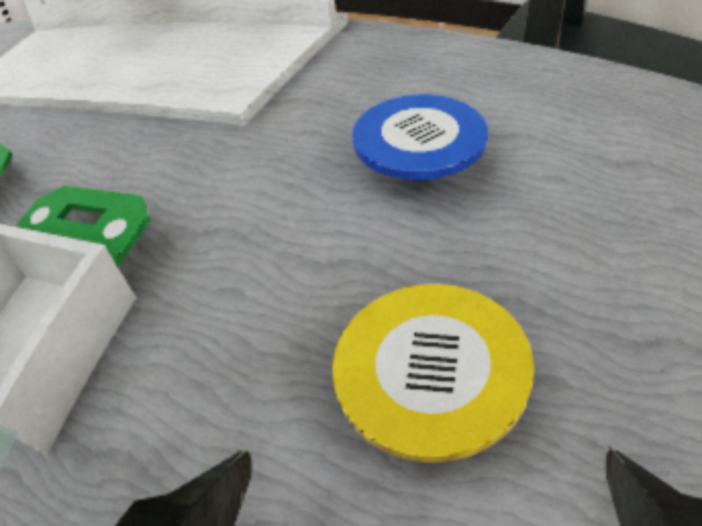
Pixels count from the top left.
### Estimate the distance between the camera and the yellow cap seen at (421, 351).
6.4 in

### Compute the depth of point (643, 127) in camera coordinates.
10.5 in

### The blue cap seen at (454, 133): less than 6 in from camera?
no

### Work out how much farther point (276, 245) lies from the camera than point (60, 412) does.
1.9 in

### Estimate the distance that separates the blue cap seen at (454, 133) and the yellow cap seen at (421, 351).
4.4 in

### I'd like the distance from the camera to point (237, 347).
8.0 in

